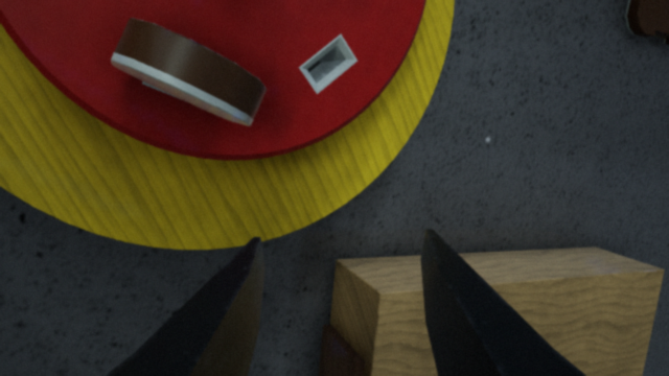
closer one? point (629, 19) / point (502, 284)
point (502, 284)
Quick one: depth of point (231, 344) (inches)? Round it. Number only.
3
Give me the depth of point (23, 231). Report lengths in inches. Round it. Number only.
7
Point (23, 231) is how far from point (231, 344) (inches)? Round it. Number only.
5
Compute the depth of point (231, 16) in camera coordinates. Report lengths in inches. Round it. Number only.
4
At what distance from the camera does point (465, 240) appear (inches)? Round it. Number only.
11
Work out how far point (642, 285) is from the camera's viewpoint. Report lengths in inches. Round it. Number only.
10
